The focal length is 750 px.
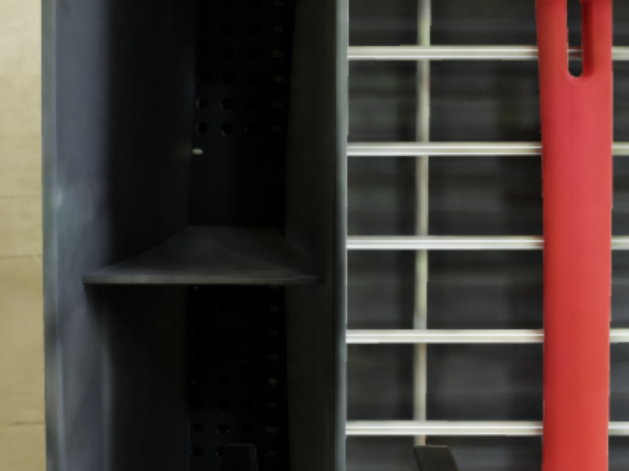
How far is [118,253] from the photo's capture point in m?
0.161

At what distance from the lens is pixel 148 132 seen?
6.93 inches

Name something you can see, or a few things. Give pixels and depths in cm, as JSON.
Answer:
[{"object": "red spatula", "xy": [578, 241], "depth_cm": 23.2}]

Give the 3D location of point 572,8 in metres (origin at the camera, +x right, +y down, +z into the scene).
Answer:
(0.091, -0.080, 0.260)

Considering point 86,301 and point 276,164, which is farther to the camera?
point 276,164

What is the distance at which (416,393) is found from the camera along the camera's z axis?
25.0 centimetres

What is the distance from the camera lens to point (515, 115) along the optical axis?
26.0cm

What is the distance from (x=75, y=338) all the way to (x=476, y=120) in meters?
0.166

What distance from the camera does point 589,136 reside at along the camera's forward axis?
0.229 meters

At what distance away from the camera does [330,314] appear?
5.66 inches

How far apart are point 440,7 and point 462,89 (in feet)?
0.099

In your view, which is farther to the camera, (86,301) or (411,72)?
(411,72)

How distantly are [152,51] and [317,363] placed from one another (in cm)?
8.2

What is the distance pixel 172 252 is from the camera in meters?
0.178

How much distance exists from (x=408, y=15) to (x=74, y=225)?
16.0 centimetres

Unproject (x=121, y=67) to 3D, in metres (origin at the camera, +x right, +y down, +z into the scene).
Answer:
(-0.041, -0.036, 0.157)

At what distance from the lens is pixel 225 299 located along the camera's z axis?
0.240 metres

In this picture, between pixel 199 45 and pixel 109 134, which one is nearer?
pixel 109 134
